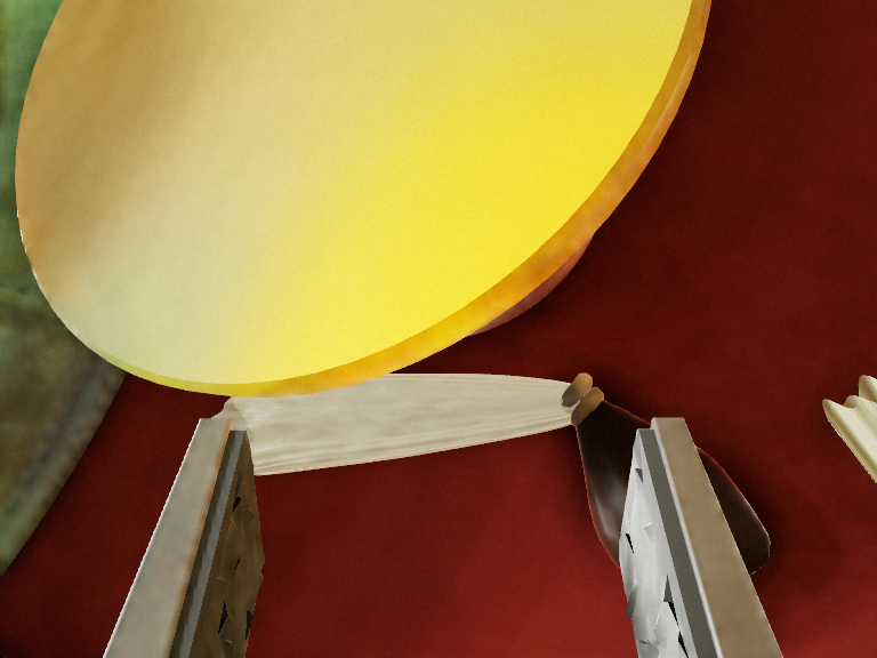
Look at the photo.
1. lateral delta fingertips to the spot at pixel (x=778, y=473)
right: 6.7 cm
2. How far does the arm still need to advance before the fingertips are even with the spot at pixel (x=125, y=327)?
5.1 cm
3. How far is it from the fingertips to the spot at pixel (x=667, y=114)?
7.0 cm
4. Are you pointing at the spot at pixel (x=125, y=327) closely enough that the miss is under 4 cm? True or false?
false
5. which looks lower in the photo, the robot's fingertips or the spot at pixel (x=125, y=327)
the robot's fingertips
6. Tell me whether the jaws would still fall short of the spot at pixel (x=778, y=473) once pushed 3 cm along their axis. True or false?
true
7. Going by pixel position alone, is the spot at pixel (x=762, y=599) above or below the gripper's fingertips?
below
